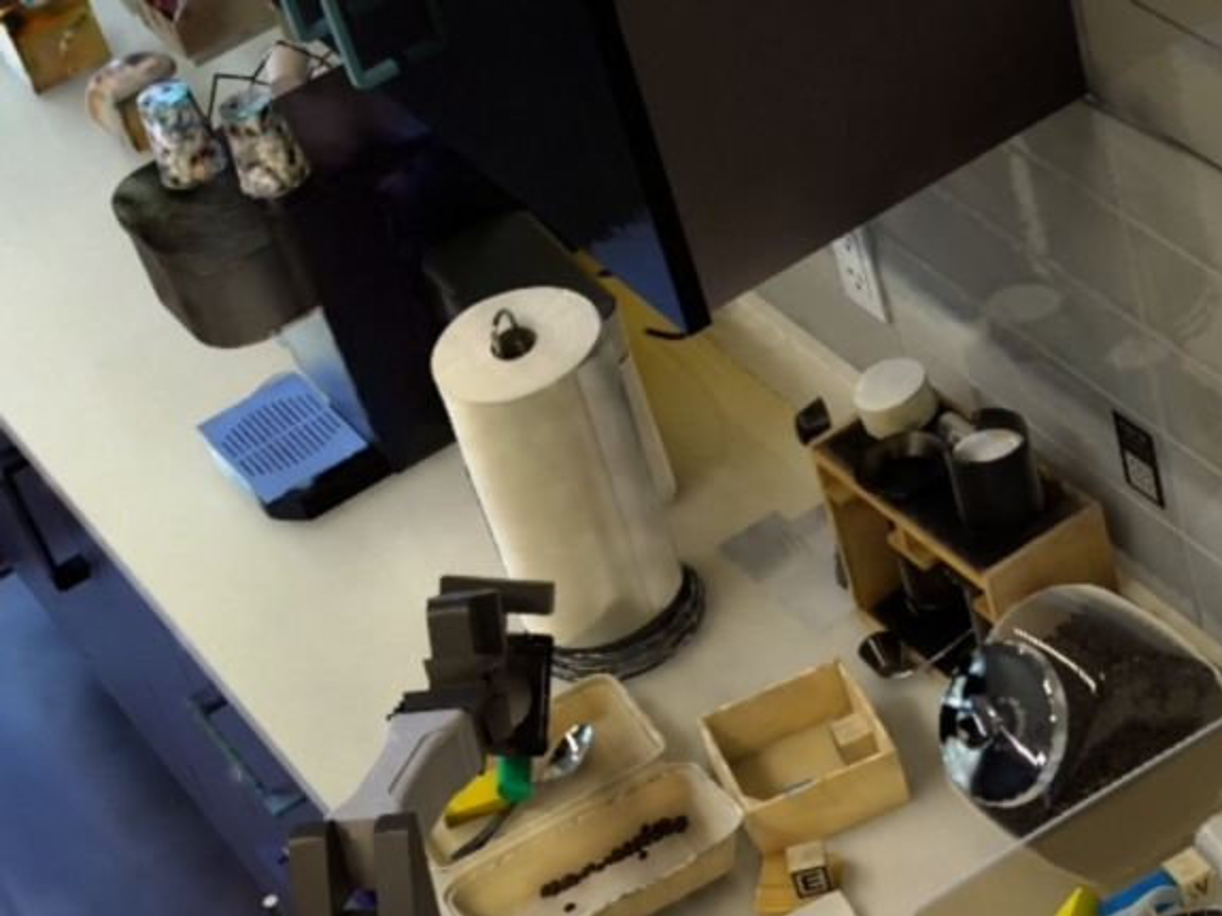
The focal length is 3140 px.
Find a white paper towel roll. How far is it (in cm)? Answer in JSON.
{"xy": [553, 411], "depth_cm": 257.8}
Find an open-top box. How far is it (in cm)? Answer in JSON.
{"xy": [751, 747], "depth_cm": 264.8}
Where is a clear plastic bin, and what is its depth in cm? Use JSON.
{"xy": [1008, 904], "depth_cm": 236.3}
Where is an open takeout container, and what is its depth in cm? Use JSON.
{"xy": [632, 781], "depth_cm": 260.7}
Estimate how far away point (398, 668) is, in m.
2.84
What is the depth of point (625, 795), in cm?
260.1
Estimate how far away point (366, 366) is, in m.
2.98
